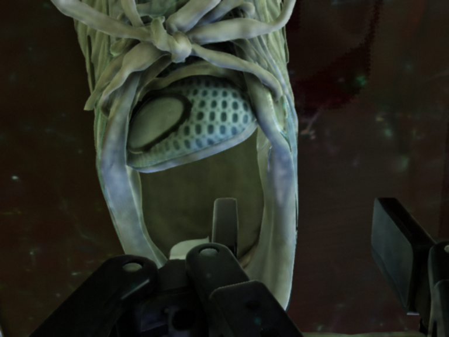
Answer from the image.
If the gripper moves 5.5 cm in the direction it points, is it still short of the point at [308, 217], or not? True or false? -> true
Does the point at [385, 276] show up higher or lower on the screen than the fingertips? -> lower
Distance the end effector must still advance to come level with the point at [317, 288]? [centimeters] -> 10.7 cm
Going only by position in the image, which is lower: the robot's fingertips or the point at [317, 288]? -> the point at [317, 288]
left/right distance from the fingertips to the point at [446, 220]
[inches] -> 4.1 in right
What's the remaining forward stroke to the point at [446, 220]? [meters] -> 0.109 m
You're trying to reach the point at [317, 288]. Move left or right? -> right
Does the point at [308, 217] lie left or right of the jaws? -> right
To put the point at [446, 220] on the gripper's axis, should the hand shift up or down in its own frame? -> down
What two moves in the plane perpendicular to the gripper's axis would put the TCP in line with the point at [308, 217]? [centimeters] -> 2.2 cm right / 4.4 cm down
